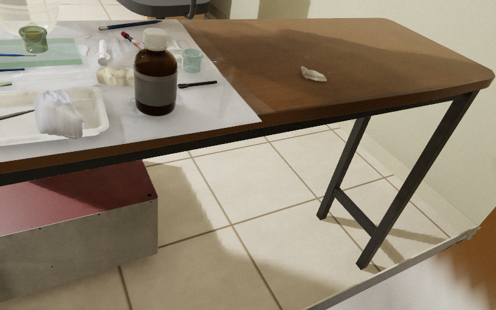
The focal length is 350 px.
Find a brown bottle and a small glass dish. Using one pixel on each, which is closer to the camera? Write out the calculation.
Brown bottle: at (161, 82), depth ≈ 42.7 cm
Small glass dish: at (36, 45), depth ≈ 51.4 cm
Compare the depths: 42.7 < 51.4
Answer: brown bottle
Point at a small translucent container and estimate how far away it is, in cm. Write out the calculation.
Pixel: (188, 66)
Edges: (192, 48), (192, 73)
Span in the image = 73 - 48 = 25 px
Real span ≈ 4.3 cm
Depth = focal length · real span / span in the image = 350 · 4.3 / 25 = 60.2 cm
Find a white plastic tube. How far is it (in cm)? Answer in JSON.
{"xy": [102, 61], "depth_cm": 54.0}
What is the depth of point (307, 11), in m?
2.08
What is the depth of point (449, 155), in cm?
147.8
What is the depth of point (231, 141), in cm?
54.3
